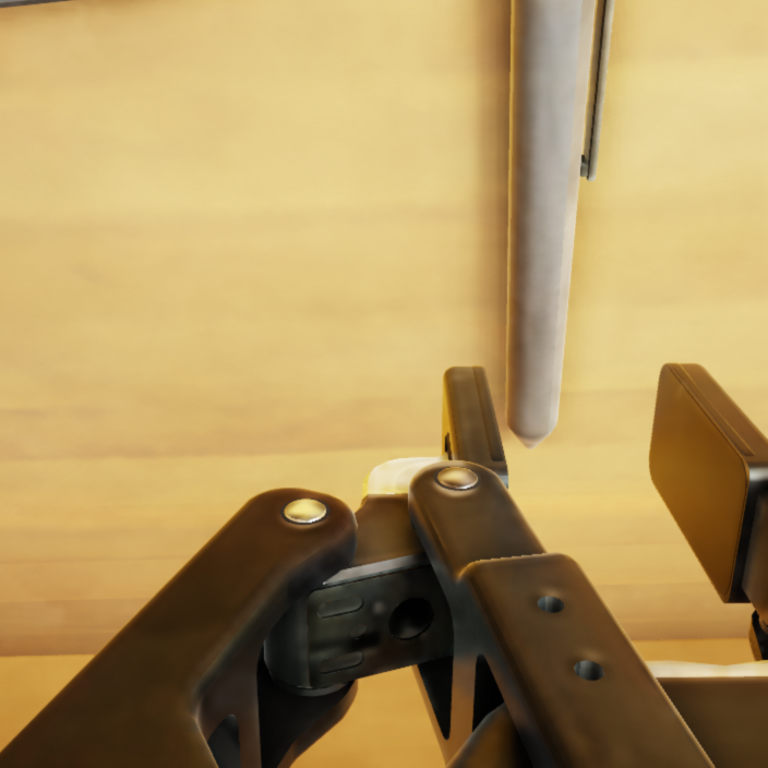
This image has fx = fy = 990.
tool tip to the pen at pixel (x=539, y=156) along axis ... 12 millimeters.
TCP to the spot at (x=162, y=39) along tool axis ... 16 millimeters.
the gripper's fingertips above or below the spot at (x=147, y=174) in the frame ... Below.
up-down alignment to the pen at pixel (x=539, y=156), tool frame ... Up: 41 millimeters.
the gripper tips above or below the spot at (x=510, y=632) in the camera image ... Above.
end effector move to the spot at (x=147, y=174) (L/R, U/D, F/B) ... Left: 73 millimeters, up: 34 millimeters, forward: 30 millimeters.
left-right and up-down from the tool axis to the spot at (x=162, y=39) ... Left: 67 millimeters, up: 59 millimeters.
